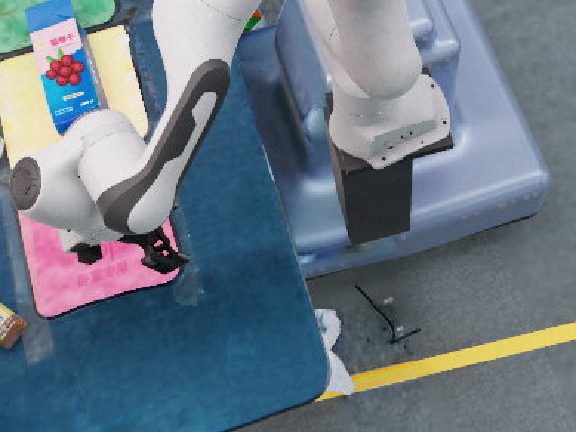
3D dist point (85,122) to point (184,36): 0.20 m
point (184,36) depth value: 1.04 m
point (57,329) camera range: 1.65 m
camera depth of point (205,185): 1.72 m
depth at point (514,151): 2.14 m
sensor-to-point (166,293) distance: 1.65 m
distance from point (57,329) to point (514,151): 1.14 m
direct distance point (166,293)–point (105,425): 0.26 m
